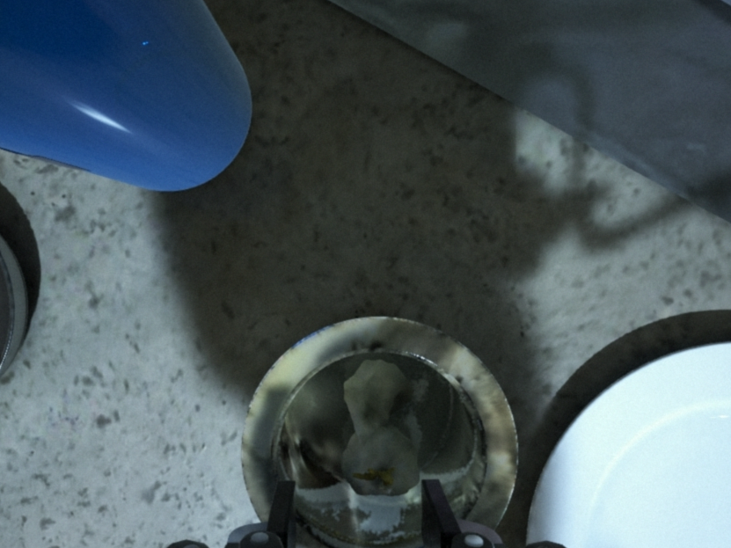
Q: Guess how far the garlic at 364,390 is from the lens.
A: approx. 27.4 cm
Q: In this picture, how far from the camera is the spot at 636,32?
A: approx. 29.0 cm
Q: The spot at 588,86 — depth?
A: approx. 29.0 cm
